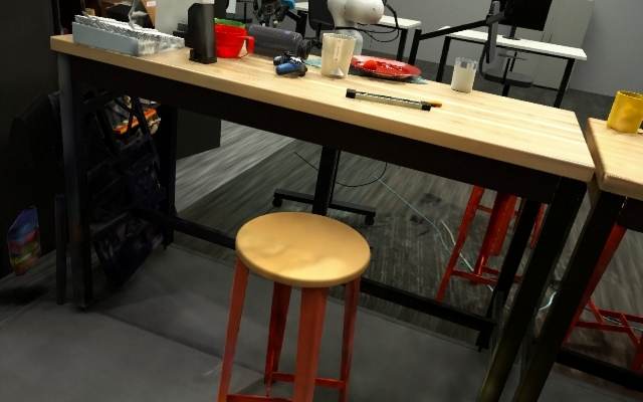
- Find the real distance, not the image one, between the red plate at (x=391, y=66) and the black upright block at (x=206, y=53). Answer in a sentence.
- It's about 2.2 feet.
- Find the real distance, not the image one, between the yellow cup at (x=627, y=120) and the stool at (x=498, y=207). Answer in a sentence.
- It's about 2.8 feet.
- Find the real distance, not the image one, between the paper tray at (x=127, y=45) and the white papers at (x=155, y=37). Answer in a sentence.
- It's about 0.3 feet.
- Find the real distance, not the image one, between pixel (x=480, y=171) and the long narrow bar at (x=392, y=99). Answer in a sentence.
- It's about 1.0 feet.
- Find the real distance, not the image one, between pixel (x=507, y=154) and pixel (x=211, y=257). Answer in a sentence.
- It's about 5.1 feet.
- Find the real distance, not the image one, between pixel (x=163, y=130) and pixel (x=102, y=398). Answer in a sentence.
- It's about 3.4 feet.
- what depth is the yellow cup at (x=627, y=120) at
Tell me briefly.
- Around 4.8 feet.
